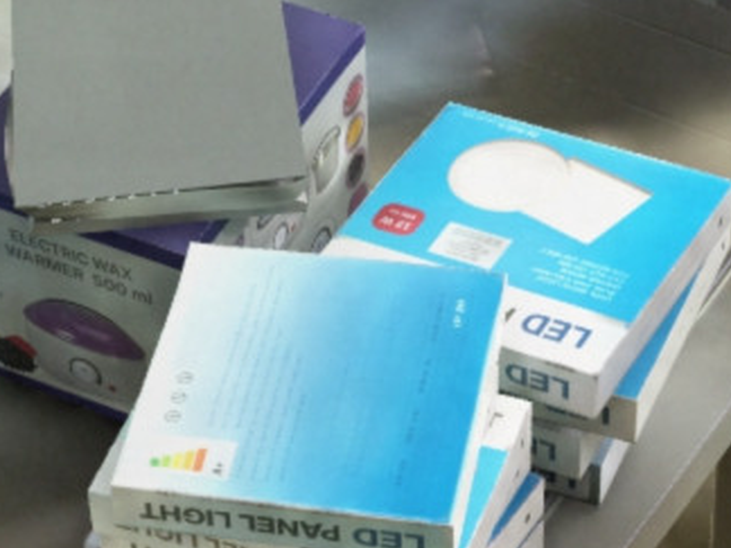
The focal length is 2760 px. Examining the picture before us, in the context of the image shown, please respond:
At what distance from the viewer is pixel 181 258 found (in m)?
1.46

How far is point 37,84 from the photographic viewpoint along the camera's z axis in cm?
152.5

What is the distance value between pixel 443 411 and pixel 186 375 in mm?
129

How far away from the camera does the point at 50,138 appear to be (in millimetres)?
1493

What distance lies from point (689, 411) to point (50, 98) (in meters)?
0.41

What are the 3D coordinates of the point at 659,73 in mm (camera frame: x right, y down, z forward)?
(191, -130, 1798)

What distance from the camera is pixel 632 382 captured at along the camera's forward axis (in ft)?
4.78

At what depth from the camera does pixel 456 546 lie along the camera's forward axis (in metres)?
1.30

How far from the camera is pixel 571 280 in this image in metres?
1.47

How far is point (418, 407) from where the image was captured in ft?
4.37

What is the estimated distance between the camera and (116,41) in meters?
1.55

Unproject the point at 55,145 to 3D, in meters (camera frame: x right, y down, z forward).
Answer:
(-0.167, -0.069, 1.489)

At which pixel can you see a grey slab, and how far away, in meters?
[152,62], 1.536 meters

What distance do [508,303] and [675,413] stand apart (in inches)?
6.91

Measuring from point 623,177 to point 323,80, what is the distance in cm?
17.8
